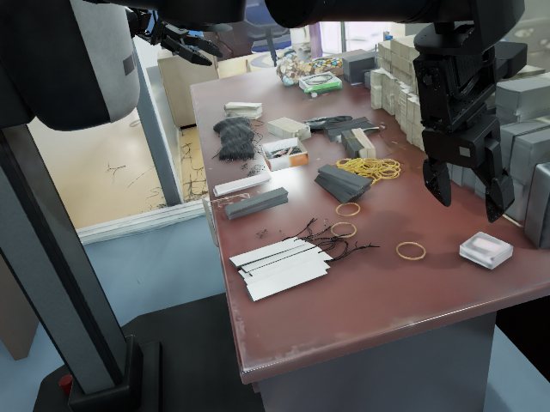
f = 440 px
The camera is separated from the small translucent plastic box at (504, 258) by 26.1 in.
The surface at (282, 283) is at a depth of 27.4 in.
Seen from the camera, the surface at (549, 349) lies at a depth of 41.1 in.
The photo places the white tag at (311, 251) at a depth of 29.7 in.
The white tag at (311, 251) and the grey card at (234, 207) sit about 8.5 in from each other.
